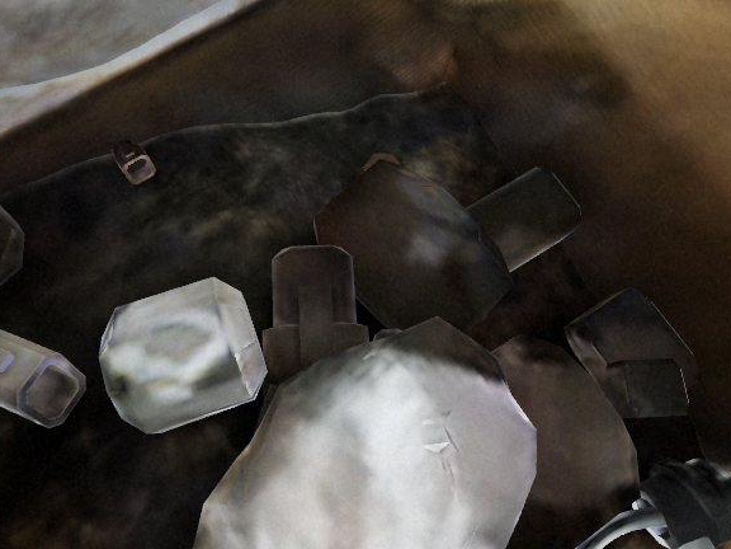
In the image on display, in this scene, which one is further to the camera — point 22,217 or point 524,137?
point 524,137

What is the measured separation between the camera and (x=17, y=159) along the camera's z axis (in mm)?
154

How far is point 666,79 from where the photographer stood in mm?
163

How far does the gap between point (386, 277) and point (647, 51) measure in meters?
0.11

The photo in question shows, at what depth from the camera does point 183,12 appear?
14.2 centimetres

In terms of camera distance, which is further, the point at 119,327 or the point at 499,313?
the point at 499,313

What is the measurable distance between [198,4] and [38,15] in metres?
0.05

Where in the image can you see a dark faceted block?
[411, 217]

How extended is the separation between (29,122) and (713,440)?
28.5 centimetres

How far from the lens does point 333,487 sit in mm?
105

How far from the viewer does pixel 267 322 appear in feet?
0.55

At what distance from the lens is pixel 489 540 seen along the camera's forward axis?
0.372 ft

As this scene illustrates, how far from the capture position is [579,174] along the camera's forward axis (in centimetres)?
22.0

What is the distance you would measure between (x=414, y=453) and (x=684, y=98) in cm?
13.5

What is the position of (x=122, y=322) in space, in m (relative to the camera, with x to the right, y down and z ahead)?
(-0.052, 0.010, 0.106)

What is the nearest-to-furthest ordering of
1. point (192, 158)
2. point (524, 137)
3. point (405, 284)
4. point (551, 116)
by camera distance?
point (405, 284) < point (192, 158) < point (551, 116) < point (524, 137)

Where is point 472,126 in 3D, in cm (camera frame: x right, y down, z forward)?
(5.4, -7.5, 26.6)

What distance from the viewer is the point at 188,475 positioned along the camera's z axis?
0.14 m
